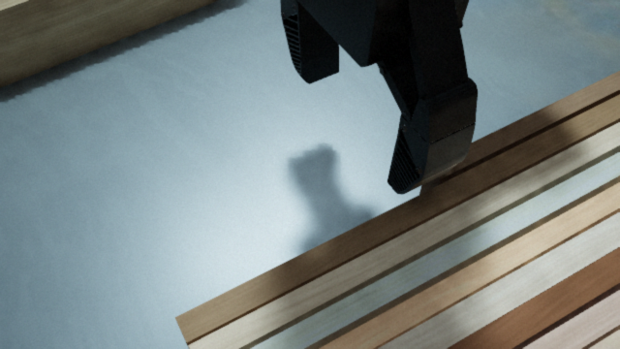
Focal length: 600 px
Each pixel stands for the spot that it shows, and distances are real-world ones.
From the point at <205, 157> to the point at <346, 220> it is 11.0 cm.
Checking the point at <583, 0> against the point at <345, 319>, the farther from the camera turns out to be the point at <583, 0>.
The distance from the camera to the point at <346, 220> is 39.1 cm.
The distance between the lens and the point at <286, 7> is 35.6 cm.
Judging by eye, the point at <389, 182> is 32.3 cm from the camera.
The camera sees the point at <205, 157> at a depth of 42.2 cm.
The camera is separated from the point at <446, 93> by 26.2 cm.
